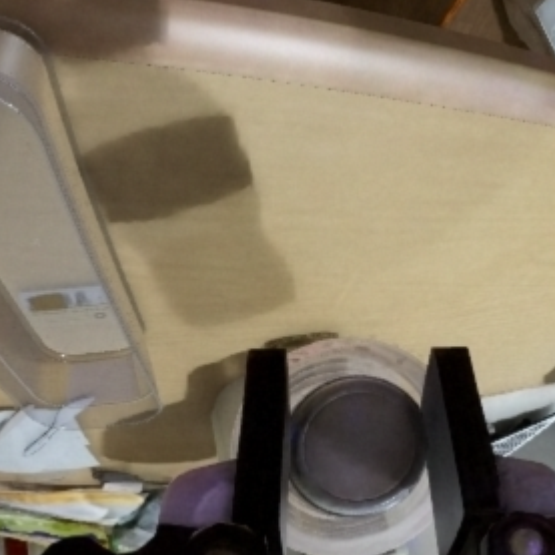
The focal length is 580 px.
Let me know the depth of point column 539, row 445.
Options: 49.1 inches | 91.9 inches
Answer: 49.1 inches
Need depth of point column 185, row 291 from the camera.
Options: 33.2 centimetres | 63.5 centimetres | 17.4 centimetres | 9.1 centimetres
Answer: 33.2 centimetres
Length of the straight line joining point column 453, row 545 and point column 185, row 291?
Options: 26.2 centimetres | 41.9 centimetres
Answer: 26.2 centimetres
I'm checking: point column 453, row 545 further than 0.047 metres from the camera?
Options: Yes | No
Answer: Yes
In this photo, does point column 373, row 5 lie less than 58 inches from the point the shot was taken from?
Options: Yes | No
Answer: Yes
